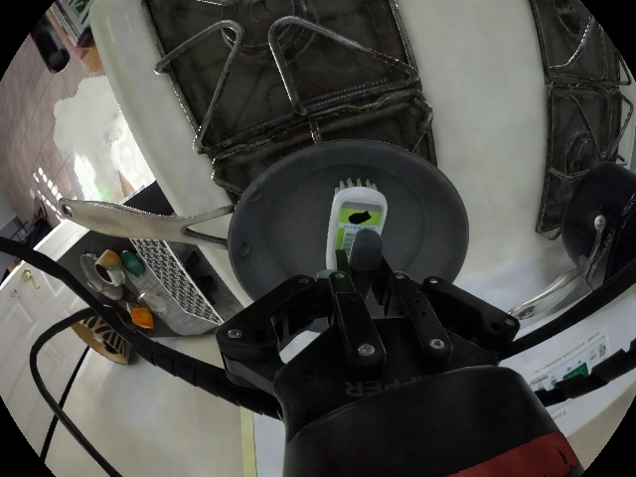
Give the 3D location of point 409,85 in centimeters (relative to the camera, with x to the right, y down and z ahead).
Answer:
(8.4, -13.9, 18.1)

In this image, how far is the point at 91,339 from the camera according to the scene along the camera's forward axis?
681 millimetres

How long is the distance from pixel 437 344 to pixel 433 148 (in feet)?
0.66

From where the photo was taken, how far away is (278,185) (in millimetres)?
192

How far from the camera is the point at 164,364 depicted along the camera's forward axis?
87 millimetres

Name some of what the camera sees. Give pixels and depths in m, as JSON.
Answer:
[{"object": "grey placemat", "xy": [188, 326], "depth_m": 0.712}, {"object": "white green brush", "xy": [358, 204], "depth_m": 0.161}, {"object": "black saucepan", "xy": [590, 191], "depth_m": 0.150}, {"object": "burner grate", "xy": [194, 40], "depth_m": 0.130}, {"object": "checkered calibration board", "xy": [178, 272], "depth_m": 0.479}]

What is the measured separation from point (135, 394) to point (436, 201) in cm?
105.0

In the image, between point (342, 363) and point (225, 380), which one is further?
point (225, 380)

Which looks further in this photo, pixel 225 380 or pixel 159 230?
pixel 159 230

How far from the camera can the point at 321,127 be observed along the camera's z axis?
0.21 metres

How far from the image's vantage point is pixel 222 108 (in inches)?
8.47

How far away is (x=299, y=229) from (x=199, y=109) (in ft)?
0.52

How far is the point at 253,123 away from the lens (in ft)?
0.74

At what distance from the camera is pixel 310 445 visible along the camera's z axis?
0.04 m

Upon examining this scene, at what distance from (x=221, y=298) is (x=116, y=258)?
33.9cm

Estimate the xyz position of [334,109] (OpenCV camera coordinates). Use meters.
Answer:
(0.014, -0.113, 0.194)

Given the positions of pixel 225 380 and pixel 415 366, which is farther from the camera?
pixel 225 380

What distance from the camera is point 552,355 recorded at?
0.552 ft
